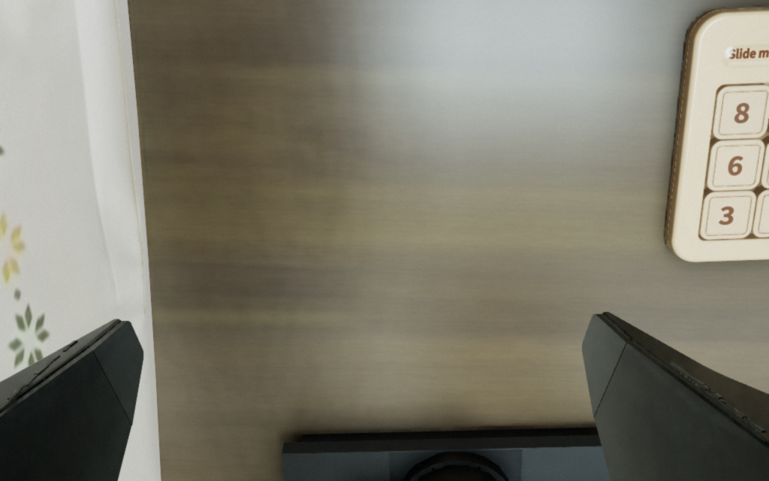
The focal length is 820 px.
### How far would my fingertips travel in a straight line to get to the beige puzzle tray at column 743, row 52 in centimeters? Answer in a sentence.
Distance is 33.4 cm.

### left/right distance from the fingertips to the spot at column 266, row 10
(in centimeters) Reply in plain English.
For the spot at column 266, row 10: 5.2 cm to the left.

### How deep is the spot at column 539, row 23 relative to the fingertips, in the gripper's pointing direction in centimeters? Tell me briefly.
Something like 26.4 cm.

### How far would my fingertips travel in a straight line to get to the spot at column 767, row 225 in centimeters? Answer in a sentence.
It's 36.6 cm.

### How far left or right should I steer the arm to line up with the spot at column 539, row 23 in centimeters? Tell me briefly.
Maybe 8.5 cm to the right.

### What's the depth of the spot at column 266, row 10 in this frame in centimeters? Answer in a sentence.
Its depth is about 40.9 cm.

